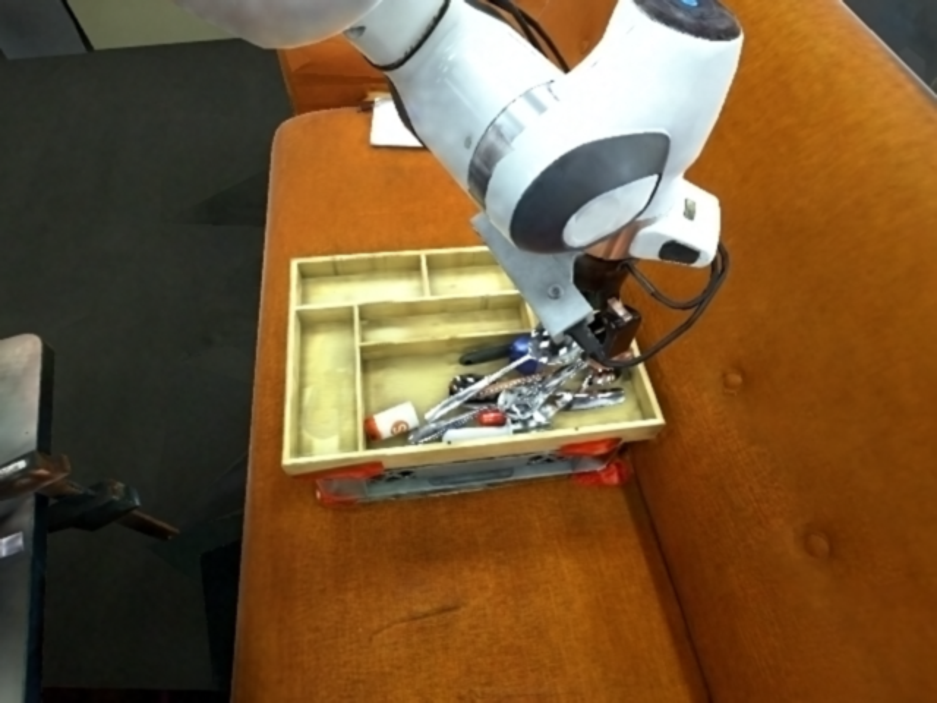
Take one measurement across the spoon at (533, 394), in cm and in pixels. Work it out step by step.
Physical span ≈ 10.4 cm
Endpoints: (500, 411), (575, 374)
Span in the image = √((575 − 500)² + (411 − 374)²) = 84 px
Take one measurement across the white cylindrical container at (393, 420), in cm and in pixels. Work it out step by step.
Physical span ≈ 6.0 cm
Endpoints: (366, 430), (415, 413)
Span in the image = √((415 − 366)² + (430 − 413)²) = 52 px
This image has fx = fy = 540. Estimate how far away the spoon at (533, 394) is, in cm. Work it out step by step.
Depth = focal length × physical span / span in the image = 540 × 10.4 / 84 = 66.9 cm
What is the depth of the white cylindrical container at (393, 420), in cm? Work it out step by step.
Depth = focal length × physical span / span in the image = 540 × 6.0 / 52 = 62.3 cm
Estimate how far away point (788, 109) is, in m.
0.619
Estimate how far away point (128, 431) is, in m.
1.251
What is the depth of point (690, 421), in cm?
64.4
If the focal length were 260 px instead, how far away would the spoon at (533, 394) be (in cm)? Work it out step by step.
Depth = focal length × physical span / span in the image = 260 × 10.4 / 84 = 32.2 cm
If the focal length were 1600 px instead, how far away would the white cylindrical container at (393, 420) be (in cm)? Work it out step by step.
Depth = focal length × physical span / span in the image = 1600 × 6.0 / 52 = 184.6 cm
